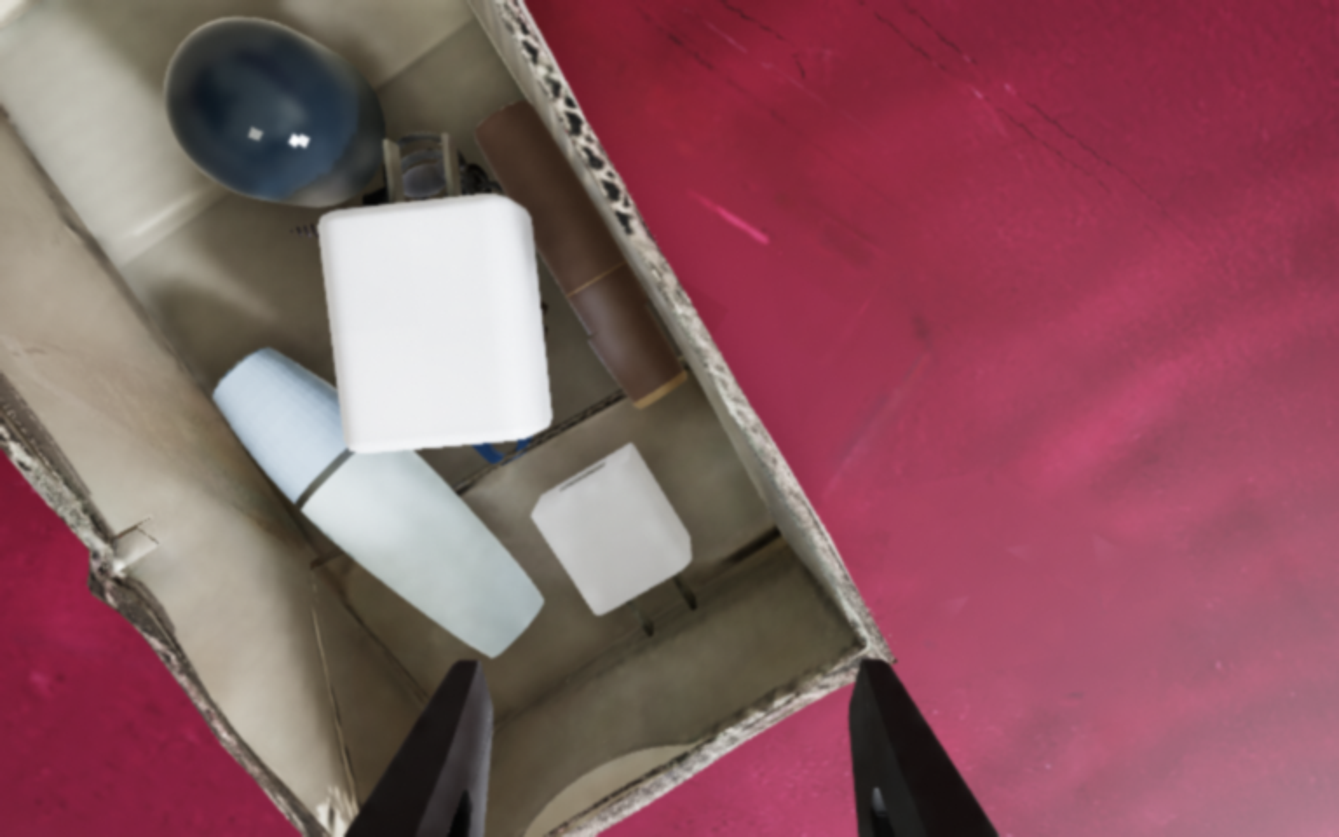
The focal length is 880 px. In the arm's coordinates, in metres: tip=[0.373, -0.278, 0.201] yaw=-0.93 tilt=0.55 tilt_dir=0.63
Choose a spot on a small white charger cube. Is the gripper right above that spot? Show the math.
Small white charger cube: pixel (600, 523)
Going straight down, the gripper lands at: (669, 480)
Offset right in the image ≈ -0.016 m
Offset up in the image ≈ -0.006 m
Image right, in the arm's axes = (cos(yaw), sin(yaw)) = (cos(-0.93), sin(-0.93)) = (0.598, -0.802)
Image up, in the arm's axes = (-sin(yaw), cos(yaw)) = (0.802, 0.598)
Move = offset right * image right + offset up * image up = -0.016 * (0.598, -0.802) + (-0.006) * (0.802, 0.598) = (-0.014, 0.009) m
Goal = tip + move = (0.373, -0.278) + (-0.014, 0.009) = (0.359, -0.269) m
Length of the move = sqrt((-0.014)^2 + 0.009^2) = 0.017 m
Lined up (within 0.02 m)? 0.017 < 0.02, so yes
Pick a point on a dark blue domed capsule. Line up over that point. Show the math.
Dark blue domed capsule: pixel (304, 152)
Going straight down, the gripper lands at: (669, 480)
Offset right in the image ≈ -0.071 m
Offset up in the image ≈ 0.075 m
Image right, in the arm's axes = (cos(yaw), sin(yaw)) = (cos(-0.93), sin(-0.93)) = (0.598, -0.802)
Image up, in the arm's axes = (-sin(yaw), cos(yaw)) = (0.802, 0.598)
Move = offset right * image right + offset up * image up = -0.071 * (0.598, -0.802) + 0.075 * (0.802, 0.598) = (0.018, 0.102) m
Goal = tip + move = (0.373, -0.278) + (0.018, 0.102) = (0.391, -0.176) m
Length of the move = sqrt(0.018^2 + 0.102^2) = 0.104 m
Already lined up (within 0.02 m)? 0.104 >= 0.02, so no
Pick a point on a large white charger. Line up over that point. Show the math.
Large white charger: pixel (435, 307)
Going straight down, the gripper lands at: (669, 480)
Offset right in the image ≈ -0.047 m
Offset up in the image ≈ 0.045 m
Image right, in the arm's axes = (cos(yaw), sin(yaw)) = (cos(-0.93), sin(-0.93)) = (0.598, -0.802)
Image up, in the arm's axes = (-sin(yaw), cos(yaw)) = (0.802, 0.598)
Move = offset right * image right + offset up * image up = -0.047 * (0.598, -0.802) + 0.045 * (0.802, 0.598) = (0.008, 0.065) m
Goal = tip + move = (0.373, -0.278) + (0.008, 0.065) = (0.381, -0.213) m
Length of the move = sqrt(0.008^2 + 0.065^2) = 0.065 m
Already lined up (within 0.02 m)? 0.065 >= 0.02, so no
